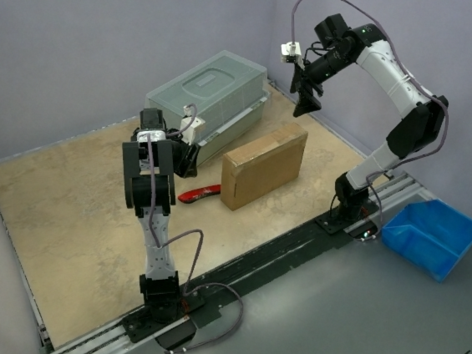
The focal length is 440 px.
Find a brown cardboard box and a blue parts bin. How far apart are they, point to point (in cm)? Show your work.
Brown cardboard box: pixel (251, 169), depth ≈ 121.7 cm
Blue parts bin: pixel (431, 232), depth ≈ 124.7 cm
Gap across the image ≈ 54.6 cm
Depth gap = 124.7 − 121.7 = 3.0 cm
Total distance = √(gap across the image² + depth gap²) = √(54.6² + 3.0²) = 54.7 cm
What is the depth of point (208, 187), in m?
1.347
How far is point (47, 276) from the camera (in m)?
1.137
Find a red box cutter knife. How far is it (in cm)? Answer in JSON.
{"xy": [211, 190], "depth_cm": 133.9}
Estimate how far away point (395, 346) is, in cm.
102.4
